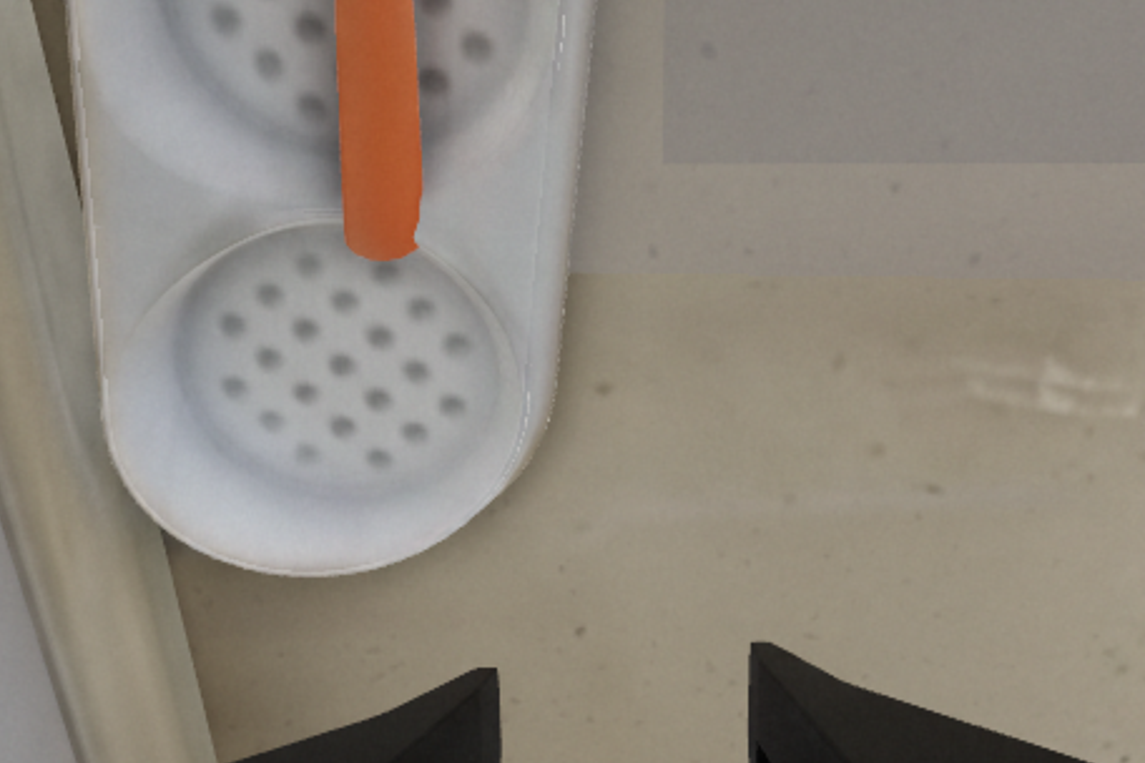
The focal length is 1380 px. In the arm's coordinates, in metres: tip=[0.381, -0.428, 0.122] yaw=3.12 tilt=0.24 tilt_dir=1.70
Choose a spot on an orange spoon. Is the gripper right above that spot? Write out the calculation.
Orange spoon: pixel (387, 192)
Where the gripper would land: (618, 200)
Error right in the picture ≈ -0.049 m
Error up in the picture ≈ 0.007 m
Picture right, in the arm's axes = (cos(yaw), sin(yaw)) = (cos(3.12), sin(3.12)) = (-1.000, 0.022)
Picture up, in the arm's axes = (-sin(yaw), cos(yaw)) = (-0.022, -1.000)
Move = error right × picture right + error up × picture up = -0.049 × (-1.000, 0.022) + 0.007 × (-0.022, -1.000) = (0.049, -0.008) m
New position = tip + move = (0.381, -0.428) + (0.049, -0.008) = (0.430, -0.436) m
Distance to move = √(0.049² + (-0.008)²) = 0.050 m
Lined up (within 0.02 m)? 0.050 ≥ 0.02, so no
